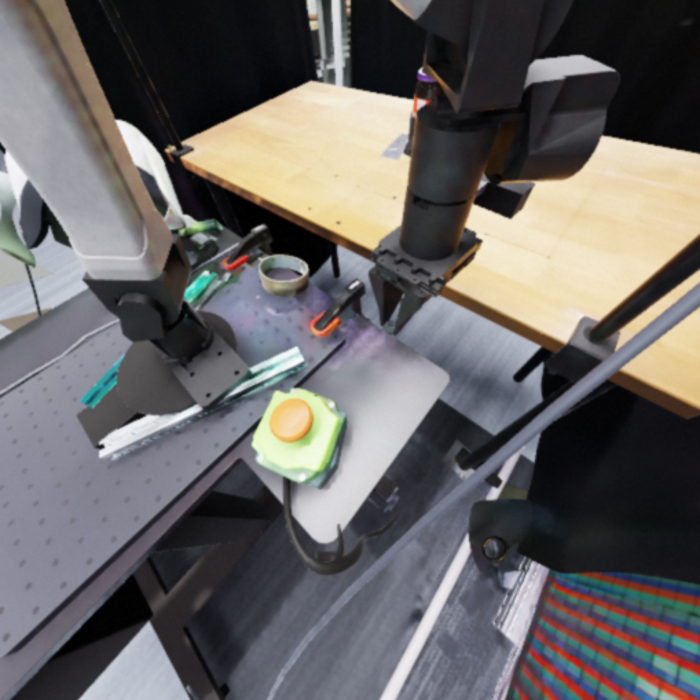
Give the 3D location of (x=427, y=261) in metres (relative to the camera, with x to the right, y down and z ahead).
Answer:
(0.071, -0.085, 0.265)

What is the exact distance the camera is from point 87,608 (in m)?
0.270

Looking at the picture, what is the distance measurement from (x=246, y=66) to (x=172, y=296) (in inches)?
41.20

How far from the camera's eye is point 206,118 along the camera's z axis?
33.01 inches

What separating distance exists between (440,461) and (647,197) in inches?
36.86

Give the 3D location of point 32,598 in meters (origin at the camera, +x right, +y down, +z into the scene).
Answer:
(-0.305, 0.235, 0.265)

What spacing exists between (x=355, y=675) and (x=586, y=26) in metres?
1.844

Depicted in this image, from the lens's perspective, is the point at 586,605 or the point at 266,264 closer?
the point at 266,264

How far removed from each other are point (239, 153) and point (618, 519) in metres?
1.218

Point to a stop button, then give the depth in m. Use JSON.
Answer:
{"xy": [316, 424], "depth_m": 0.288}

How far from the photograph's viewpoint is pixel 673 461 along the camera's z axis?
532 millimetres

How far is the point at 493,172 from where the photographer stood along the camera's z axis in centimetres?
21.9

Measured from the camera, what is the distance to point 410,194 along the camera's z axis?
0.230 meters

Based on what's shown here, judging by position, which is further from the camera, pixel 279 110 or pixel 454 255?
pixel 279 110

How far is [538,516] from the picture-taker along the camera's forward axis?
0.901 m

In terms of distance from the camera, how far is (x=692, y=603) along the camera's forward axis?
0.494 metres

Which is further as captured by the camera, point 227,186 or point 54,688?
point 227,186

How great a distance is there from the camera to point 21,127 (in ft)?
0.483
